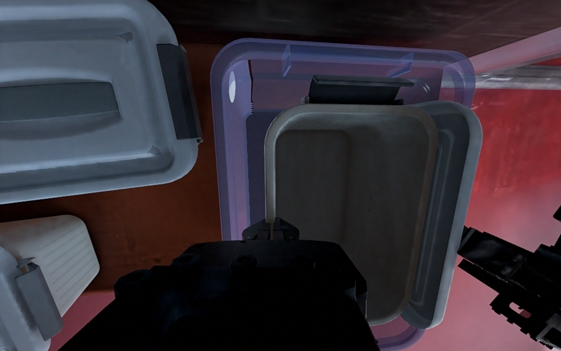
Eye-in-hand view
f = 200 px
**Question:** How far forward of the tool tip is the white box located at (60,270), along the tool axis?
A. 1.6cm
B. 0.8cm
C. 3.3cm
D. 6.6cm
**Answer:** D

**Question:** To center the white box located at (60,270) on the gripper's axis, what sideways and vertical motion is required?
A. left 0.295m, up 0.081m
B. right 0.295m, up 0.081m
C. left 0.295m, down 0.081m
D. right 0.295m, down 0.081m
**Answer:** C

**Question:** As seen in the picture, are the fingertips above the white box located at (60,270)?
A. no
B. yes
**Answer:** B

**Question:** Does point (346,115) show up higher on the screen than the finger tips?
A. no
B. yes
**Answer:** B

